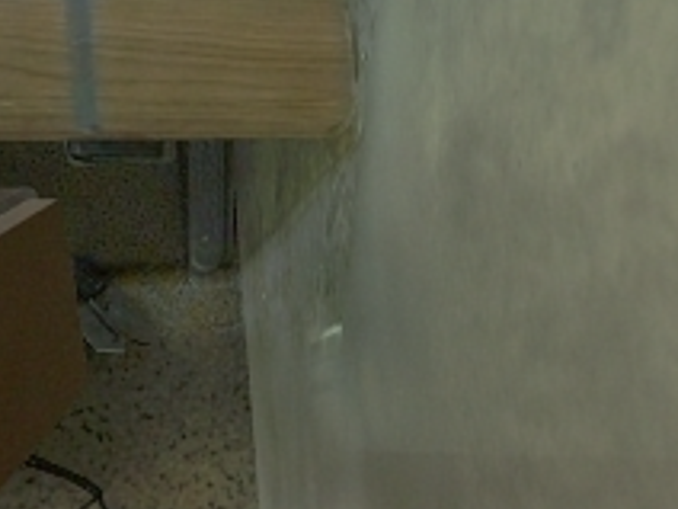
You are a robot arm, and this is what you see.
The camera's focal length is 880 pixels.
what is distance of the spot at column 33, row 126 to the camera
(Unit: cm) Answer: 74.1
In terms of depth, which comes first from the camera: the spot at column 167, row 68 or the spot at column 596, row 465? Answer: spot at column 596, row 465
How much distance separates the camera from the spot at column 219, row 104 (cm)? Answer: 77.7
Which sits in front relative to the camera, the spot at column 602, row 273 or the spot at column 382, row 270? Answer: spot at column 602, row 273
